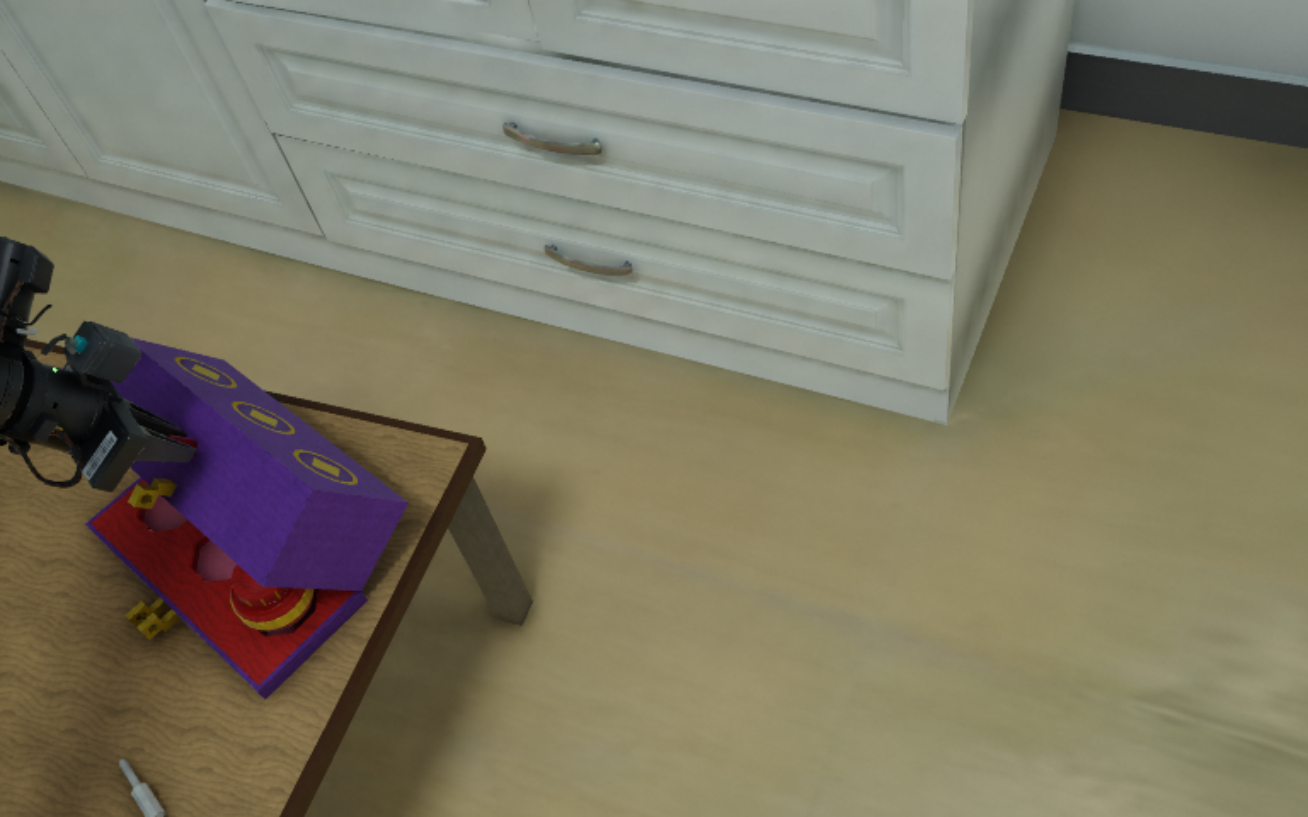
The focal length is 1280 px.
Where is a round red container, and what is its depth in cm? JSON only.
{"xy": [293, 599], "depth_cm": 100.7}
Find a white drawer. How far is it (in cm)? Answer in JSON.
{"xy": [430, 228], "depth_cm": 151.5}
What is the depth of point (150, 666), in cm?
104.7
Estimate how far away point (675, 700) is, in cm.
127.5
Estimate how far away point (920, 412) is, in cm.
142.0
